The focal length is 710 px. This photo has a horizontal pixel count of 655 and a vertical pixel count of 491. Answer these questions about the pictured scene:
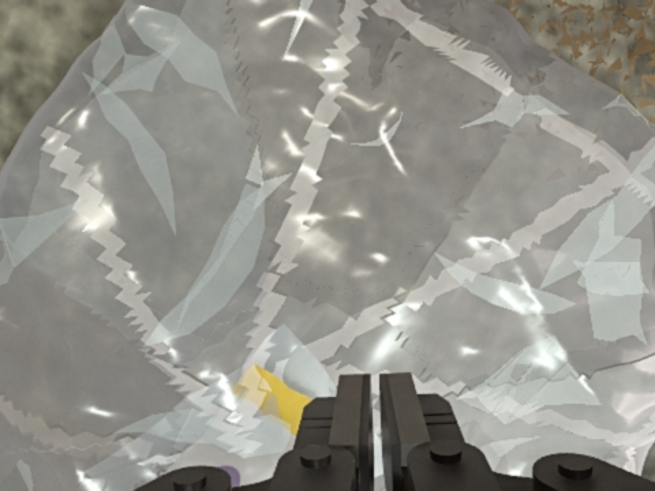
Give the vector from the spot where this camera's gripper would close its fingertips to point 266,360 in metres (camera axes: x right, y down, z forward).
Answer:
(-0.035, 0.007, 0.135)

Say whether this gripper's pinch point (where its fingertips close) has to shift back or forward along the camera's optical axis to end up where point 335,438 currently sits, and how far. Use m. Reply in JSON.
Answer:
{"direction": "back", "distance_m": 0.028}

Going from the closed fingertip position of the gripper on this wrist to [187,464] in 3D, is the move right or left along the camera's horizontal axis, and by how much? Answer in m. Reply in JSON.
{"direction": "left", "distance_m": 0.067}

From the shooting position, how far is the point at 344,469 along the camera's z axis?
0.352 ft

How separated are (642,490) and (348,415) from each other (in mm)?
52

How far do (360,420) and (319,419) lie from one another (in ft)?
0.047

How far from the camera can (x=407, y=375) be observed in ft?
0.484

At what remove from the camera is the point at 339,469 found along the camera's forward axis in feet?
0.352

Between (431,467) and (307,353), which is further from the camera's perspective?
(307,353)

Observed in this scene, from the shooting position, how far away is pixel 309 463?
4.26 inches

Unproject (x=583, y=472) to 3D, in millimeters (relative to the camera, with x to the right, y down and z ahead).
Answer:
(36, 32, 100)

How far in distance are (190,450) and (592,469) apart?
21.3 cm

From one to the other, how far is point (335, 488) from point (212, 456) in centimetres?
19.6

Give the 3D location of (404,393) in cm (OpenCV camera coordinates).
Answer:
(1.5, 2.9, 13.8)

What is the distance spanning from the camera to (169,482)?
107 mm

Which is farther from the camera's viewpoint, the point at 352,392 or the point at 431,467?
the point at 352,392

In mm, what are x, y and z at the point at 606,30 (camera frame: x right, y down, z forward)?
(117, -90, 294)

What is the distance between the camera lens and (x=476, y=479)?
10.2cm

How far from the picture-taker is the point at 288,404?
0.922 feet

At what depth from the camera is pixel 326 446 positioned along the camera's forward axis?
11.2 cm

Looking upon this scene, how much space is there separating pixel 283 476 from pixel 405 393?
3.9cm

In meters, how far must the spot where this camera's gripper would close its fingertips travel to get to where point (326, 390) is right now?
0.138

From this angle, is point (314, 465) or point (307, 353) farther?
point (307, 353)

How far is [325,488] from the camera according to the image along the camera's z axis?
102 millimetres

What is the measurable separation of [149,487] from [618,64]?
0.267 m

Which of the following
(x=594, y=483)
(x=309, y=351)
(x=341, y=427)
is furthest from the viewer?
(x=309, y=351)

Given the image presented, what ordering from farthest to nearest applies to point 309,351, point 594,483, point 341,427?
point 309,351 → point 341,427 → point 594,483
